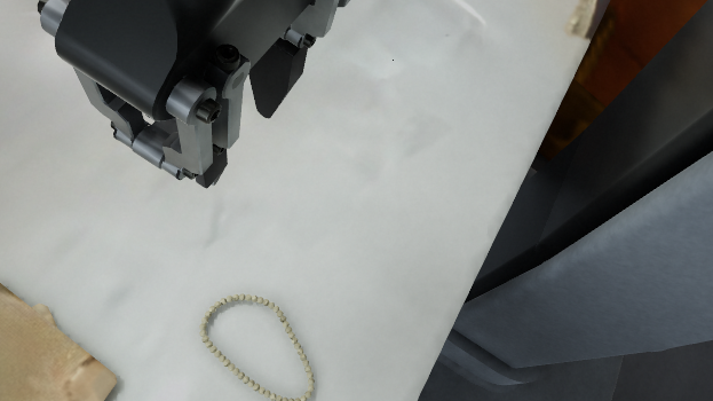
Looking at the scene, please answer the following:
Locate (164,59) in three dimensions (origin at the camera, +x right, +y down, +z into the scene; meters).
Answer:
(-0.038, -0.028, 0.096)

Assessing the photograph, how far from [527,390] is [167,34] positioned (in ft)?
2.476

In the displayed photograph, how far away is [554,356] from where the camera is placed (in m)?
0.527

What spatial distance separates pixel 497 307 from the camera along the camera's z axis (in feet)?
1.633

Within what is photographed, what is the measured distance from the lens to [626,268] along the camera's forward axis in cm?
31.9

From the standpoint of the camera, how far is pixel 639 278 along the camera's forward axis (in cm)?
32.1

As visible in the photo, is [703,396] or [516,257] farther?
[703,396]

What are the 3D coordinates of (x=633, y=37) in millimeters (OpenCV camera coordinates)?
(636, -374, 1057)

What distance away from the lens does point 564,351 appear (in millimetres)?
498

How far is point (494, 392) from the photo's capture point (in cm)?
70.1

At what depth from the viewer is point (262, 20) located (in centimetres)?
12.3

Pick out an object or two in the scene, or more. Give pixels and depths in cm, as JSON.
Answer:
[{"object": "beige bead necklace", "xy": [213, 308], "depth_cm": 27.1}]

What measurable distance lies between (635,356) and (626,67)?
26.18 inches

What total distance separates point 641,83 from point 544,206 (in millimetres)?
142

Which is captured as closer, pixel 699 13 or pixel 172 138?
pixel 172 138

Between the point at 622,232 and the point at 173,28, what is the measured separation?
0.289m

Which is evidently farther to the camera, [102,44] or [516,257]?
[516,257]

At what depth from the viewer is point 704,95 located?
0.245 m
